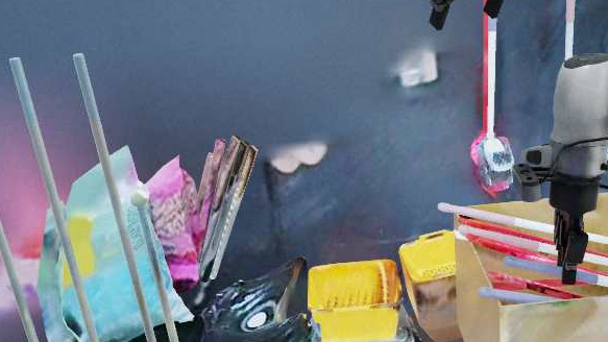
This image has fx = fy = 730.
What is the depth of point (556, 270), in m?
1.203
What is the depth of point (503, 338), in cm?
113.8
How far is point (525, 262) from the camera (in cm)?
120.8
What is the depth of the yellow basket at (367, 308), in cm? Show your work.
Actual size ≈ 21.7 cm
Edges: (307, 306), (403, 297)
Size in pixels = √((403 − 307)² + (306 − 297)²) = 96 px
Depth = focal length × actual size / size in pixels = 730 × 21.7 / 96 = 165.0 cm
